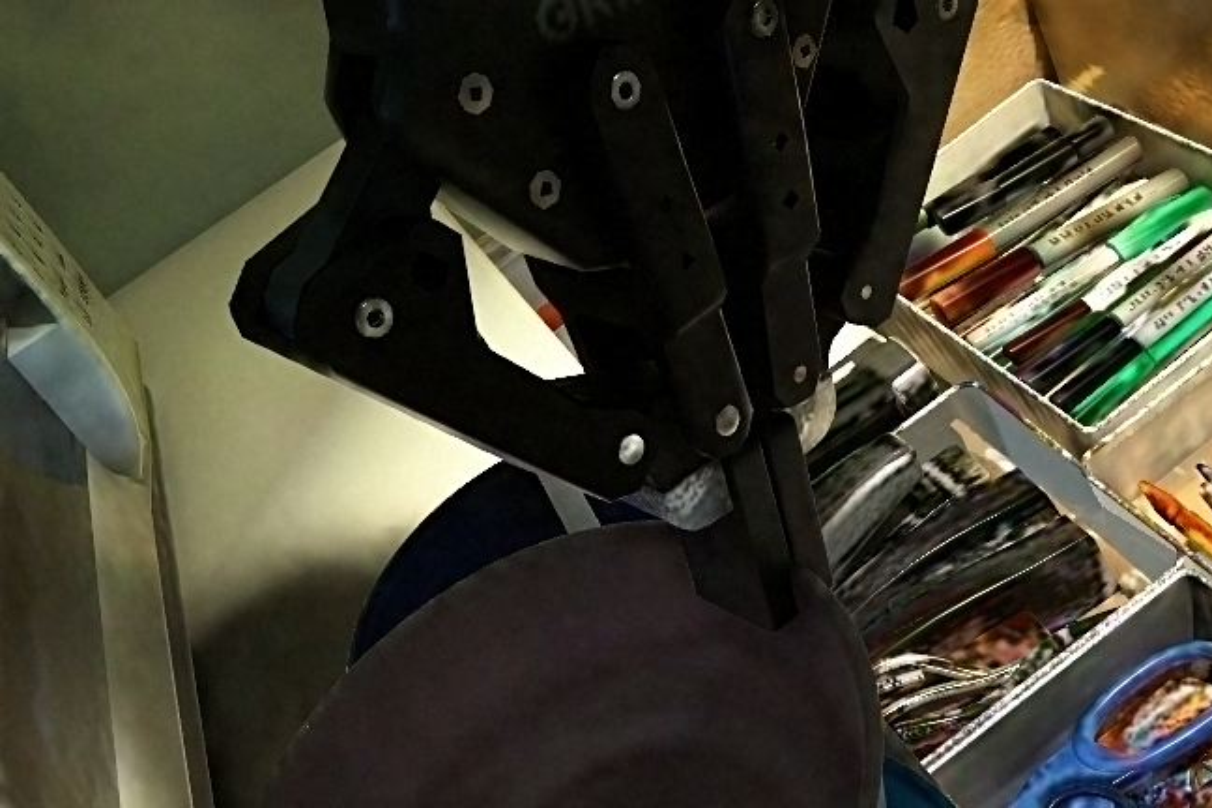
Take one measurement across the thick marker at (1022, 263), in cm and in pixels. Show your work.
Actual span ~ 14.4 cm
Endpoints: (933, 315), (1183, 173)
Span in the image = sqrt((1183 - 933)**2 + (315 - 173)**2) = 288 px
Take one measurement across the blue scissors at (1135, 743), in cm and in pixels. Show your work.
Actual span ~ 3.5 cm
Endpoints: (1095, 699), (1158, 768)
Span in the image = sqrt((1158 - 1095)**2 + (768 - 699)**2) = 93 px
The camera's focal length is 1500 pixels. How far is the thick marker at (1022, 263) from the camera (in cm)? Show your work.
Distance from the camera = focal length * actual span / span in the image = 1500 * 14.4 / 288 = 75.0 cm
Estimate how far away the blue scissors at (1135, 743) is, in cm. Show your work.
Distance from the camera = focal length * actual span / span in the image = 1500 * 3.5 / 93 = 56.5 cm
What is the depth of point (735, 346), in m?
0.242
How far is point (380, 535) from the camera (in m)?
0.505
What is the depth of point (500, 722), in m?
0.293
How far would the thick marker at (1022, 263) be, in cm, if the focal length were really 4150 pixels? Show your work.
Distance from the camera = focal length * actual span / span in the image = 4150 * 14.4 / 288 = 207.5 cm
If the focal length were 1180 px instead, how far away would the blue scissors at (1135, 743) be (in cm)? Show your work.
Distance from the camera = focal length * actual span / span in the image = 1180 * 3.5 / 93 = 44.4 cm
